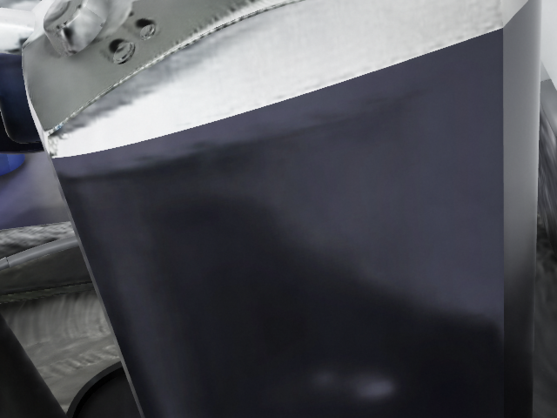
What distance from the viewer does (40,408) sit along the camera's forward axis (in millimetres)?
549

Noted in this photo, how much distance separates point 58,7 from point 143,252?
109mm

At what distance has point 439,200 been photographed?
532mm

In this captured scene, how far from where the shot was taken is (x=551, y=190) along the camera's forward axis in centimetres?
83.4

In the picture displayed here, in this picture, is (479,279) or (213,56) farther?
(479,279)

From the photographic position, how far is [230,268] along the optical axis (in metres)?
0.531

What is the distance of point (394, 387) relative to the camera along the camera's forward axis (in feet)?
1.901

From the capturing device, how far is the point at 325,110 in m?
0.498

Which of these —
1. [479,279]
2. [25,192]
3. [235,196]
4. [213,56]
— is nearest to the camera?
[213,56]

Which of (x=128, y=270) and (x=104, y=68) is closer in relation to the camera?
(x=104, y=68)

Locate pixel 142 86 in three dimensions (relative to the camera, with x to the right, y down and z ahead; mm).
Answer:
(-54, -48, 485)

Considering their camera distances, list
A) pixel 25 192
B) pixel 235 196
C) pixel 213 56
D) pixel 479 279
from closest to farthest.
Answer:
pixel 213 56 < pixel 235 196 < pixel 479 279 < pixel 25 192

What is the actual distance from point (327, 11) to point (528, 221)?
16.4 cm

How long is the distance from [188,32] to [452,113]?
0.380ft

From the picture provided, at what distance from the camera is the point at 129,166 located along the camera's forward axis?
50.2cm

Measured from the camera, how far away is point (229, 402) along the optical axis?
0.571m

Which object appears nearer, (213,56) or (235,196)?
(213,56)

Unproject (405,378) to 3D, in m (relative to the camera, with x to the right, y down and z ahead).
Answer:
(0.060, 0.080, 0.578)

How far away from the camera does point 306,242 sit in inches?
20.83

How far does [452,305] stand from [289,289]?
0.078 m

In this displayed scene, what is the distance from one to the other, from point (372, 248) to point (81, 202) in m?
0.128

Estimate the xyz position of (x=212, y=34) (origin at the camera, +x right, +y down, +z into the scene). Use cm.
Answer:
(-2.6, -6.8, 47.8)
